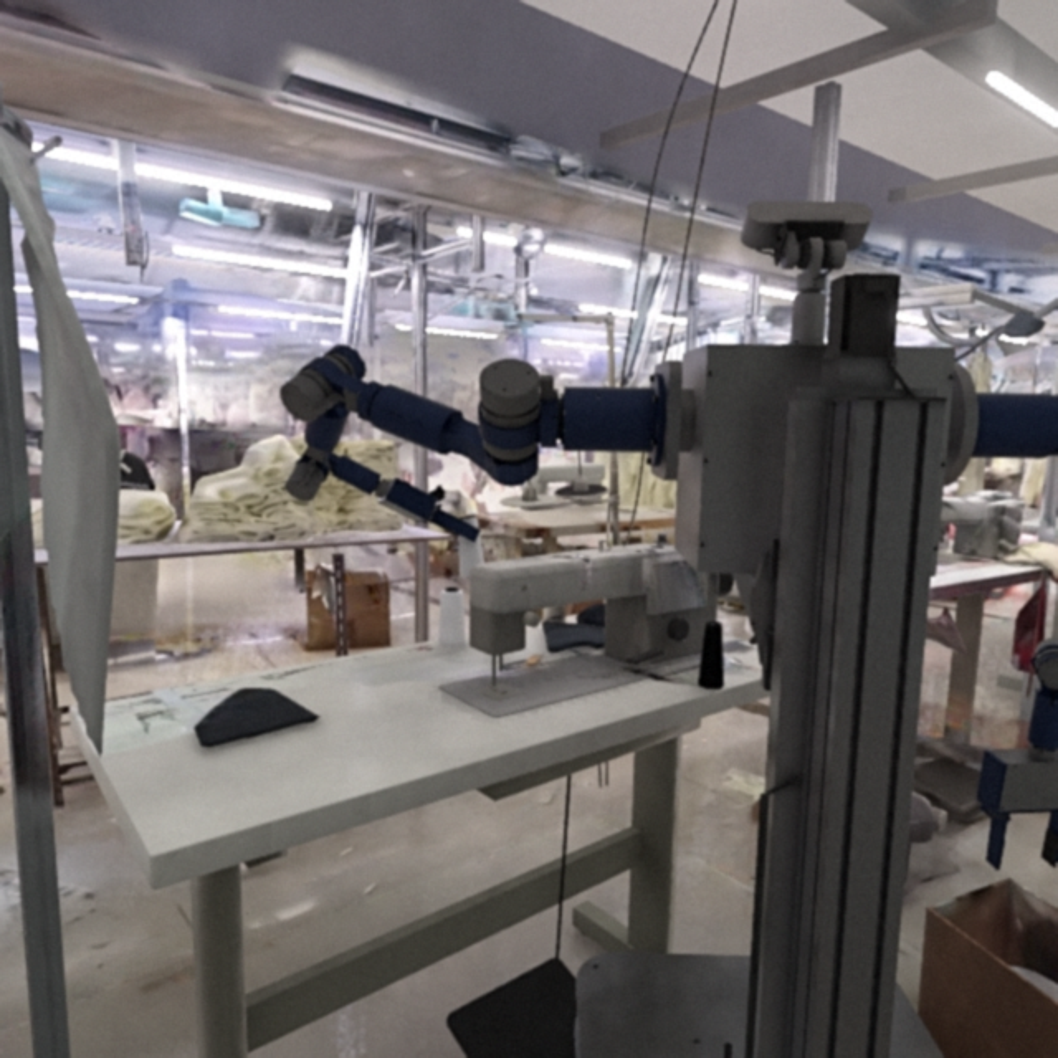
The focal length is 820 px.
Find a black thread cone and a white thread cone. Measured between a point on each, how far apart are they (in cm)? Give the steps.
Black thread cone: pixel (716, 680), depth ~ 140.9 cm
White thread cone: pixel (457, 614), depth ~ 164.1 cm
Difference in the image plane ~ 47.4 cm
Depth difference = 164.1 - 140.9 = 23.2 cm
Distance = sqrt(difference in the image plane**2 + depth difference**2) = sqrt(47.4**2 + 23.2**2) = 52.8 cm
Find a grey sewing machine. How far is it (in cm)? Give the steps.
Location: (643, 620)
Edge pixels: (570, 552), (597, 692)
Span in the image = sqrt((597 - 570)**2 + (692 - 552)**2) = 143 px
Physical span ~ 24.8 cm
Depth = focal length * physical span / span in the image = 820 * 24.8 / 143 = 142.2 cm
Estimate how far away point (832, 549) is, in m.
0.802
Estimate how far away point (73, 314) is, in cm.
85.2
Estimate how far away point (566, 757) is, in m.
1.210
